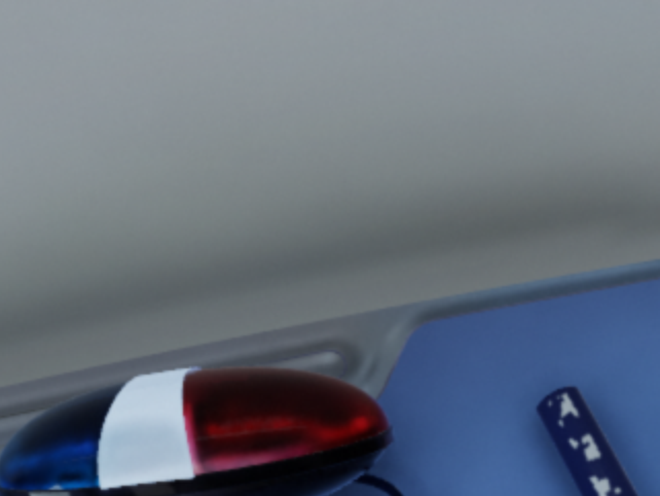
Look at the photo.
What's the depth to the blue battery at pixel [595, 488] (m)? Answer in a sentence.
It's 0.168 m away.
what is distance of the point at [278, 484] to the camera
Answer in m. Tell me briefly.
Depth: 0.151 m.
What's the distance to the point at [89, 437] from the camera position (m)? Tell me briefly.
0.155 m from the camera.
Straight-line distance, the point at [278, 484] to the blue battery at pixel [595, 488] (m)? Answer in a sentence.
That's roughly 0.083 m.
Tell me how far into the scene the point at [221, 445] sits, measured from the camera. Answer in m. Tell me briefly.
Around 0.150 m.
Tell me the distance from the camera to the point at [52, 412]. Answer in m. Answer in a sentence.
That's 0.169 m.
